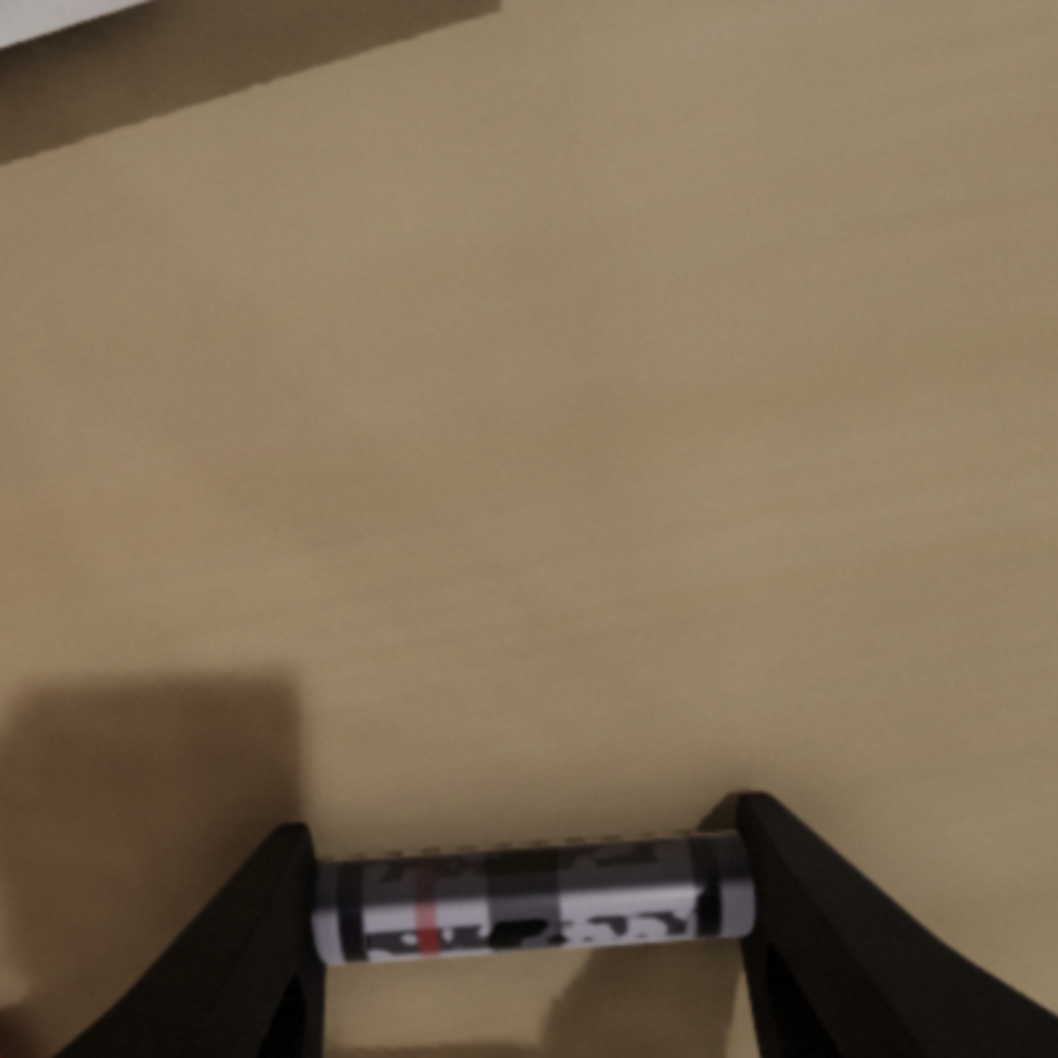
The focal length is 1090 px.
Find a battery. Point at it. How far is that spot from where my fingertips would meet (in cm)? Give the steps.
Where the fingertips would meet: pixel (526, 852), depth ≈ 11.4 cm
Battery: pixel (621, 907), depth ≈ 10.5 cm
Ahead = object depth − fingertip depth = 10.5 − 11.4 = -0.9 cm
Right of the fingertips ≈ 0.9 cm
Down from the fingertips ≈ 0.4 cm
Total distance = √(ahead² + right² + down²) = √((-0.9)² + 0.9² + 0.4²) = 1.3 cm
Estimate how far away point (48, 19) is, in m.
0.07
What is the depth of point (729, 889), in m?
0.10
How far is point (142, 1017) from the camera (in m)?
0.07
